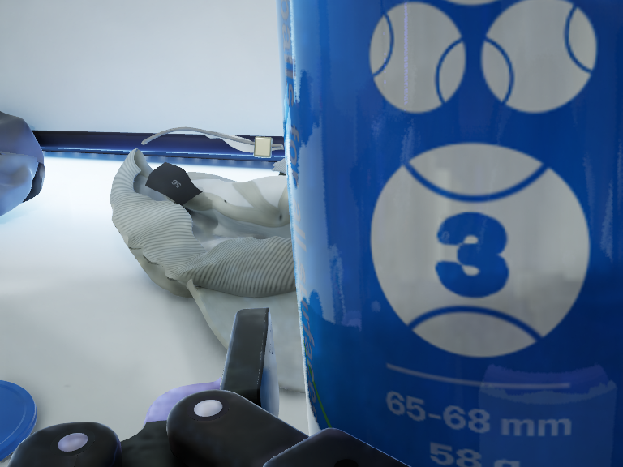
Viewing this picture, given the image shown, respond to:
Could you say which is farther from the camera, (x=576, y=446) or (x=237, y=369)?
(x=237, y=369)

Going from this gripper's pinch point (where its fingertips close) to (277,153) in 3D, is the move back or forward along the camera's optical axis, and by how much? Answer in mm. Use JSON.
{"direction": "forward", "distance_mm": 414}

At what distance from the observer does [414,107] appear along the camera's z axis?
0.306 feet

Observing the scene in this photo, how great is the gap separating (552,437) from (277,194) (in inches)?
14.60

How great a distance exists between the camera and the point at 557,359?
0.327ft

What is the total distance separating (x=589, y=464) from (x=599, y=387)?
12 mm

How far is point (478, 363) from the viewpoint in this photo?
102 mm

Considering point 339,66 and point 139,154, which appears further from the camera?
point 139,154

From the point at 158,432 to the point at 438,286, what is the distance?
0.049m

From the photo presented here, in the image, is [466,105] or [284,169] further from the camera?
[284,169]

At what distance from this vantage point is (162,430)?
11.4cm

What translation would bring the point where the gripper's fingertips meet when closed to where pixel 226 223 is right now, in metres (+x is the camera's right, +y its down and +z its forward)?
(-0.092, -0.025, 0.331)

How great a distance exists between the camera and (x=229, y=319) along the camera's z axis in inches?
14.60

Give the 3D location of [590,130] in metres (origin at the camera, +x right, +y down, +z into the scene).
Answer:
(0.034, -0.012, 0.089)

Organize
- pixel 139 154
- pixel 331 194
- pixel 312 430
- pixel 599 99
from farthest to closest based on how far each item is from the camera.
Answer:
1. pixel 139 154
2. pixel 312 430
3. pixel 331 194
4. pixel 599 99

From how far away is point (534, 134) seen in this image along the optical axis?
0.294ft

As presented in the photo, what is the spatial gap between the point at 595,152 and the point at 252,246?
0.317 metres

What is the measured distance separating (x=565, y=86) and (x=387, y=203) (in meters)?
0.027

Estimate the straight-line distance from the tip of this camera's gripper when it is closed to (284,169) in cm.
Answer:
36.8

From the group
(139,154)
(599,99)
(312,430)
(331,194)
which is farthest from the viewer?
(139,154)

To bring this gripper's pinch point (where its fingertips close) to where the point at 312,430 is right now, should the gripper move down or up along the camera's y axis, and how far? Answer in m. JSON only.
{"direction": "down", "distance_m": 0.018}

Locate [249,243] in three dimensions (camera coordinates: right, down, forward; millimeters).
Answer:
(-34, 6, 404)

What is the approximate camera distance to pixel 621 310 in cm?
9.8

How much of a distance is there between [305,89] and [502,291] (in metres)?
0.040

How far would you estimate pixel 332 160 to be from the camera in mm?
105

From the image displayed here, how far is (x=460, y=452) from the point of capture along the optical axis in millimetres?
108

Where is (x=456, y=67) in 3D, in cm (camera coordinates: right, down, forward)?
(1.7, -2.0, 8.9)
